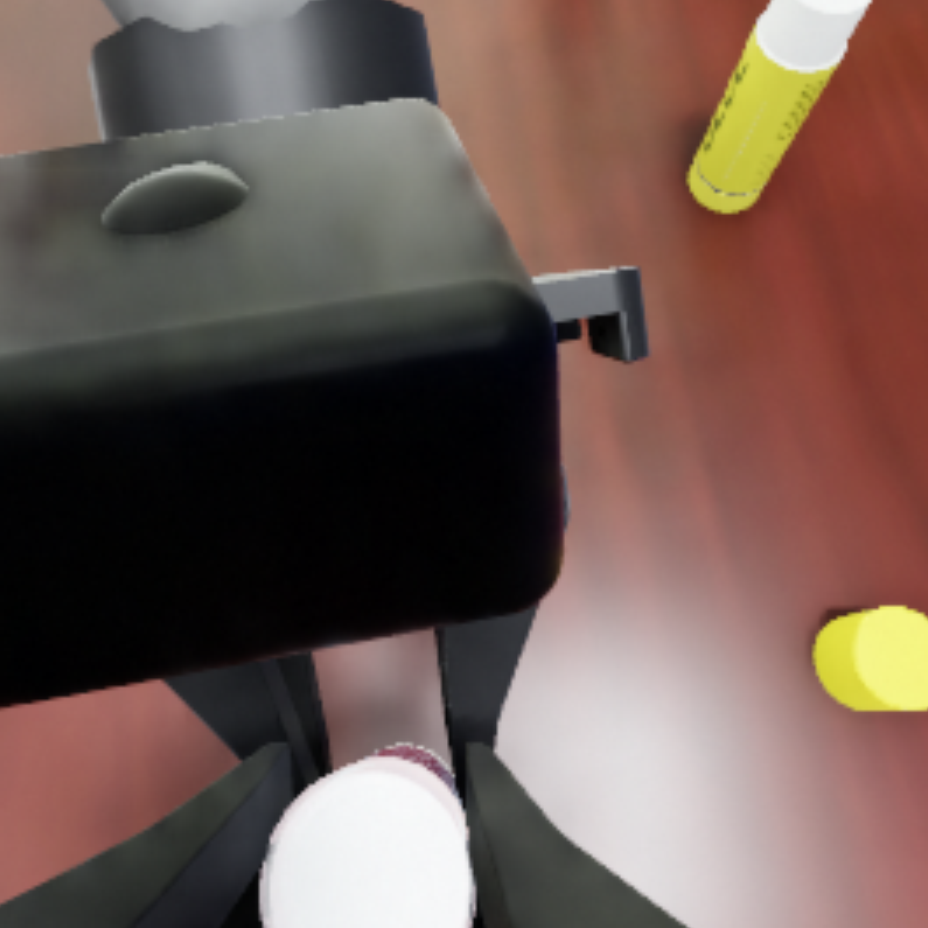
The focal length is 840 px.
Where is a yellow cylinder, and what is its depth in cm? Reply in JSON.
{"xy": [870, 674], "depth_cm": 21.0}
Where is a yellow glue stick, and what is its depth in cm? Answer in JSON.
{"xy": [800, 47], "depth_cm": 22.0}
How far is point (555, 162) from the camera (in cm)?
29.8
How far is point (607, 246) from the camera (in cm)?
28.5
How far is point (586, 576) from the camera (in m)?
0.24
